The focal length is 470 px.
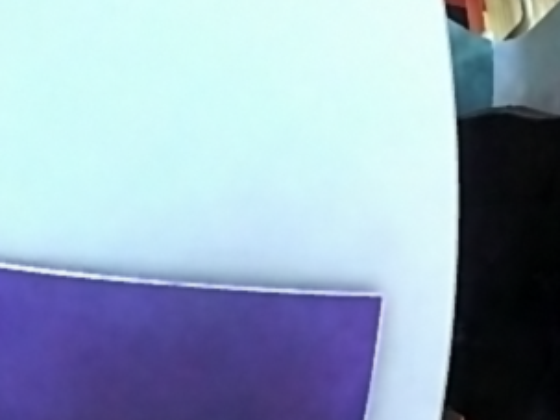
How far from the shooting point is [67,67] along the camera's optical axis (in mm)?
181

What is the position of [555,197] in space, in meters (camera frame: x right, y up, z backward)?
(0.223, 0.009, -0.336)

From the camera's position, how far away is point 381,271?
20.3 centimetres

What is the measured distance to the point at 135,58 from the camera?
18.6 centimetres

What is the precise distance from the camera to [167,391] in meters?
0.18

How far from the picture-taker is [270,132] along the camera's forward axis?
0.20 m

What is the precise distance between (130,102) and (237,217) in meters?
0.07

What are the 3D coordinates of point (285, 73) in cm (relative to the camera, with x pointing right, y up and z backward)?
(0.3, 5.9, -19.7)

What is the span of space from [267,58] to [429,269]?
118 millimetres

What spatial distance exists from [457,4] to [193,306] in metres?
1.11

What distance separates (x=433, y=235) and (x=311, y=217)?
0.06 m

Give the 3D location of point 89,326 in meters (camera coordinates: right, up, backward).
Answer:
(-0.075, -0.047, -0.173)

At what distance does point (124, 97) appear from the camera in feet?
0.61

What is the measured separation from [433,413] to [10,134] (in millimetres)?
236

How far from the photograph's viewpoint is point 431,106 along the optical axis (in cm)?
20.8

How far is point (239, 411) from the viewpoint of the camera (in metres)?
0.18

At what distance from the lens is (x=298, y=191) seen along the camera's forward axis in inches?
7.77

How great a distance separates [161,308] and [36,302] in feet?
0.17
